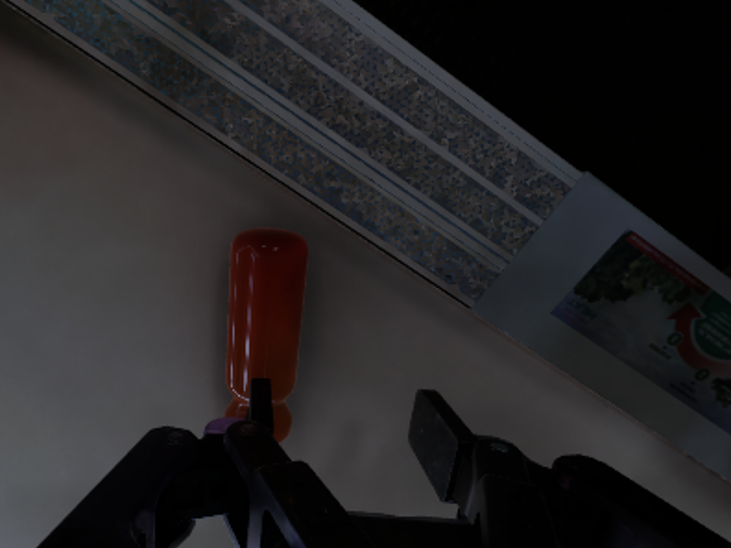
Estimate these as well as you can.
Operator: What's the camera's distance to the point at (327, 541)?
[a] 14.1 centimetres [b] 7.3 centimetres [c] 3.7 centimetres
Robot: [b]
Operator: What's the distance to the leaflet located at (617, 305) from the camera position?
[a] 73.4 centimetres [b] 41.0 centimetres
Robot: [b]
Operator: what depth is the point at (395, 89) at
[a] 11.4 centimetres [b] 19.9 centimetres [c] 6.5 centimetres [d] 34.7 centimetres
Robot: [d]
